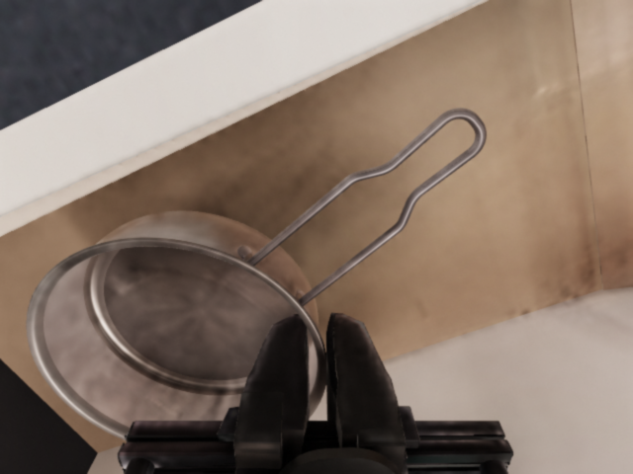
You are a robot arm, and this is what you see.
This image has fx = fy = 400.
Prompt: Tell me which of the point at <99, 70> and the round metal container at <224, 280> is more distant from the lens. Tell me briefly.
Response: The farther one is the point at <99, 70>.

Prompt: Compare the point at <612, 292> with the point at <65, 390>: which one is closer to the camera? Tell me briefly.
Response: It's the point at <65, 390>.

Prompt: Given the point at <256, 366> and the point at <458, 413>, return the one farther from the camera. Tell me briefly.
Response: The point at <458, 413>, by depth.

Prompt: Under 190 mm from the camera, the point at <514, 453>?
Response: yes

